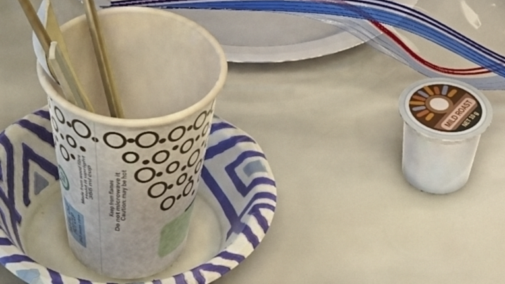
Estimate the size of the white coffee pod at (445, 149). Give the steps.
True size ≈ 6.2 cm
Edge pixels: (445, 78), (445, 192)
Size in pixels = 192 − 78 = 114 px
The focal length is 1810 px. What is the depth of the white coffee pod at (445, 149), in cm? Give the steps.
Distance = focal length × true size ÷ size in pixels = 1810 × 6.2 ÷ 114 = 98.4 cm
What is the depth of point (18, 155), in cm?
92.4
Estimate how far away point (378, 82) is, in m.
1.052
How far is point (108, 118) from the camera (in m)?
0.823
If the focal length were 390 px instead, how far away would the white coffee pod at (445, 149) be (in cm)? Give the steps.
Distance = focal length × true size ÷ size in pixels = 390 × 6.2 ÷ 114 = 21.2 cm
